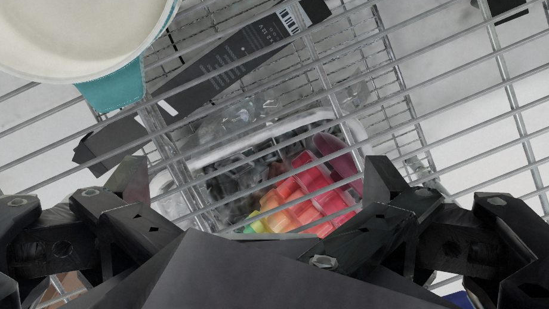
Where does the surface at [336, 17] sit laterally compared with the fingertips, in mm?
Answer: I need to move sideways to line up with the surface at [336, 17], and the move is 48 millimeters to the right.
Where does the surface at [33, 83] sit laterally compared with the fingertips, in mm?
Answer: I need to move sideways to line up with the surface at [33, 83], and the move is 137 millimeters to the left.
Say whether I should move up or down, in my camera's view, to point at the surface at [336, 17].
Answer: To be aimed dead at the surface at [336, 17], I should move in my camera view up.
